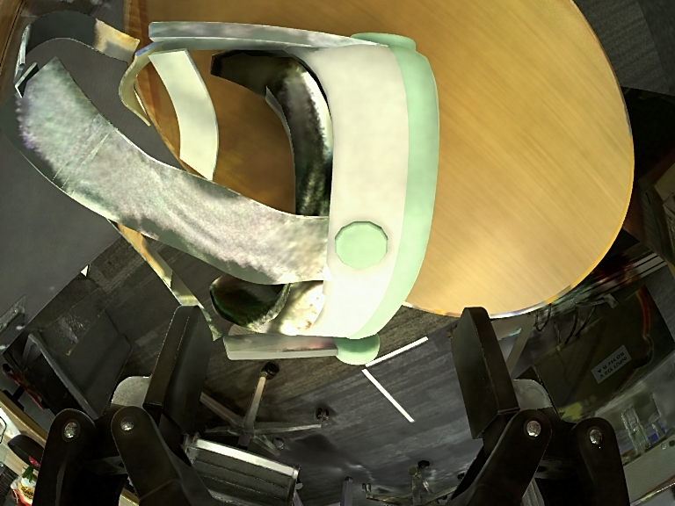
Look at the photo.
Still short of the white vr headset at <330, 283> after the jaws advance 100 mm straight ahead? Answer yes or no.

no

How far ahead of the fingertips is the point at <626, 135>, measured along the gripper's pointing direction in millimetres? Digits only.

129

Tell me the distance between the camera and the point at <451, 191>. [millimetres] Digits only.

247

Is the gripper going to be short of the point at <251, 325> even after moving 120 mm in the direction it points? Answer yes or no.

no

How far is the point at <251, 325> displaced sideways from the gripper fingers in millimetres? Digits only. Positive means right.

-52

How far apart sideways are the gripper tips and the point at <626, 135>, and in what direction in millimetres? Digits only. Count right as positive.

231

